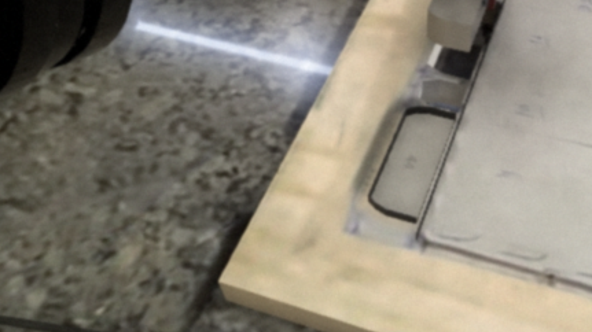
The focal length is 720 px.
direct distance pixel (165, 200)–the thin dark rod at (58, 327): 0.080 m
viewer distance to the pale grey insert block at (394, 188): 0.343 m
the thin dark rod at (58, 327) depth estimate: 0.333 m
